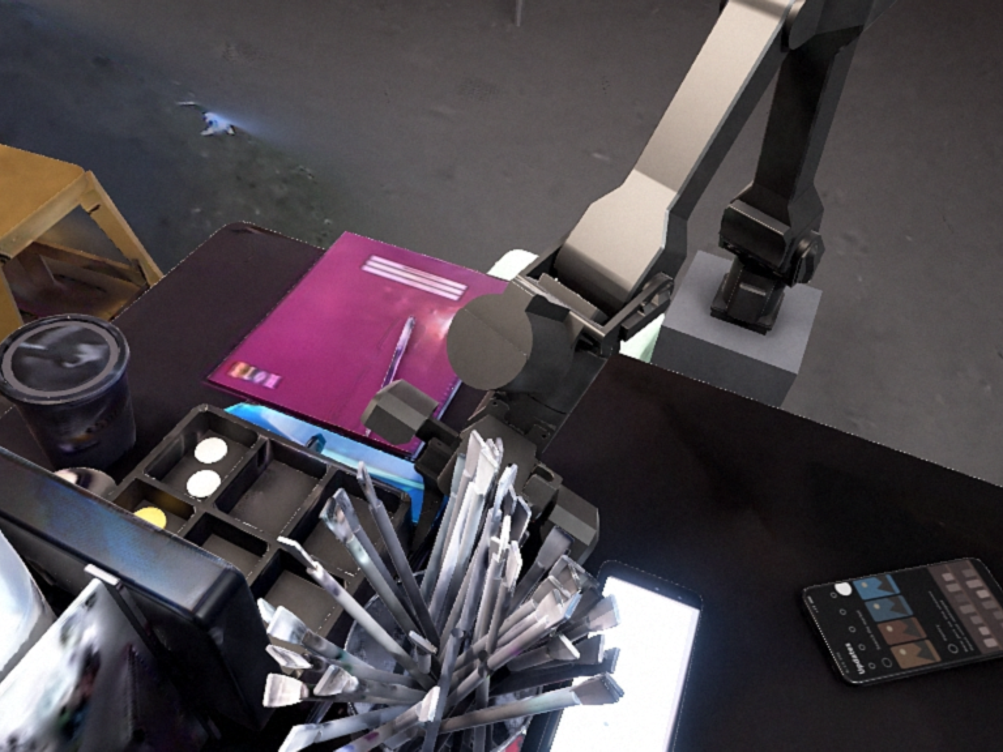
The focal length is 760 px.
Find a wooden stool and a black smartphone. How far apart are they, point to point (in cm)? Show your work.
Wooden stool: at (8, 196), depth ≈ 130.7 cm
Black smartphone: at (942, 627), depth ≈ 56.4 cm
Gap in the image plane ≈ 125.9 cm
Depth gap = 130.7 − 56.4 = 74.3 cm
Straight-line distance = √(gap in the image plane² + depth gap²) = √(125.9² + 74.3²) = 146.2 cm
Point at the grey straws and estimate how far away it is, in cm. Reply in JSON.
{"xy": [519, 662], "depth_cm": 36.7}
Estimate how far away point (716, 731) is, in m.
0.515
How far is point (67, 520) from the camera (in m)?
0.354
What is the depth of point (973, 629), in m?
0.564
